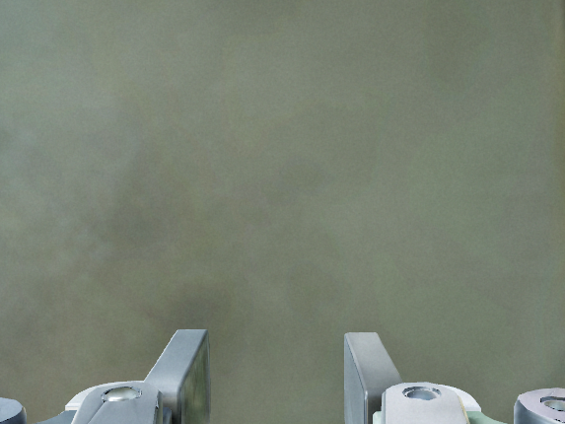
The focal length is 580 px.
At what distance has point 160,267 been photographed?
0.19 m

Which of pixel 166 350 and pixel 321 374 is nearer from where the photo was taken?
pixel 166 350

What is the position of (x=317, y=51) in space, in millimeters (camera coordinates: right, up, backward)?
(12, 55, -197)

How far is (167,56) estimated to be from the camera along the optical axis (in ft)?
0.62

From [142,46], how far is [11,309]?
0.305 feet

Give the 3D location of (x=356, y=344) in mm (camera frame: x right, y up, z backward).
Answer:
(15, -27, -122)

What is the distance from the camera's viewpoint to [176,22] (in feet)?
0.62

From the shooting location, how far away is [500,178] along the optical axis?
0.21 metres

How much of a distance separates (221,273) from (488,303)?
0.310ft

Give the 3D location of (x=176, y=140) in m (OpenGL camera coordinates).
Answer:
(-0.035, 0.023, -0.190)

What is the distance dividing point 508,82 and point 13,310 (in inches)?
7.23

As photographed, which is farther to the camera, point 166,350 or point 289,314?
point 289,314

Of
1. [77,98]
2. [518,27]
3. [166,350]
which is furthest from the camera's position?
[518,27]

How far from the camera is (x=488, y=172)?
20.6 cm

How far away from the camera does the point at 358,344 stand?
12.1 centimetres

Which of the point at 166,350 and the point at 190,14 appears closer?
the point at 166,350

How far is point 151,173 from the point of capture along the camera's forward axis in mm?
189

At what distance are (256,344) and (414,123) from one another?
0.09 meters

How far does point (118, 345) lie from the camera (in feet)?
0.62

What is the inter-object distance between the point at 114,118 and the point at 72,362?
79 mm

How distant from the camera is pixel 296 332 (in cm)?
19.7

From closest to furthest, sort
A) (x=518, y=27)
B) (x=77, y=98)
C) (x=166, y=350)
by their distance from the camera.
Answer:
1. (x=166, y=350)
2. (x=77, y=98)
3. (x=518, y=27)

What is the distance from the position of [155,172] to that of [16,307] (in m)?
0.06
